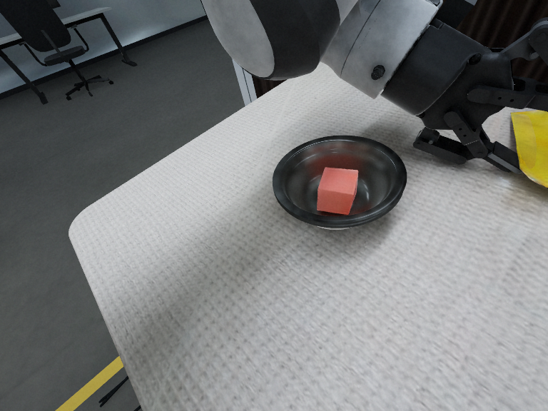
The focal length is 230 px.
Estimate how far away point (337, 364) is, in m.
0.178
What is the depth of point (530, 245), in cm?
20.8
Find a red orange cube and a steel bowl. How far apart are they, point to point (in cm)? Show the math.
Red orange cube: pixel (341, 189), depth: about 23.0 cm
Steel bowl: pixel (374, 182), depth: about 26.0 cm
Gap in the image plane: about 4.8 cm
Depth gap = 26.0 - 23.0 = 3.0 cm
Distance = sqrt(gap in the image plane^2 + depth gap^2) = sqrt(4.8^2 + 3.0^2) = 5.7 cm
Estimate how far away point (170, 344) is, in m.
0.209
